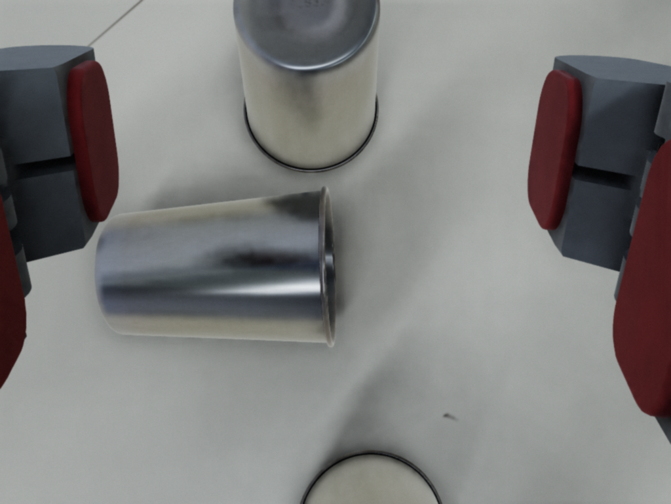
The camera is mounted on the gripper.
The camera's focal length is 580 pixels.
Input: So which is further, the silver cup at x=238, y=274 or point x=159, y=170?
[A] the silver cup at x=238, y=274
[B] point x=159, y=170
Output: B
Input: So which is further, point x=592, y=85 or point x=353, y=281?
[A] point x=592, y=85
[B] point x=353, y=281
Output: B
Input: So which is further, point x=299, y=27 or point x=576, y=199?
[A] point x=299, y=27
[B] point x=576, y=199
Output: A
Input: please estimate depth for point x=630, y=440
[A] 243 millimetres
[B] 59 millimetres
[C] 496 millimetres
[D] 119 millimetres
Output: A
Input: What is the distance between the camera and point x=329, y=279?
[A] 127 millimetres
[B] 249 millimetres
Output: B
Input: How far would I have to move to get from the silver cup at x=238, y=274 to point x=299, y=27 in a straight line?
[A] 129 millimetres
[B] 82 millimetres
[C] 203 millimetres
[D] 320 millimetres
Output: B
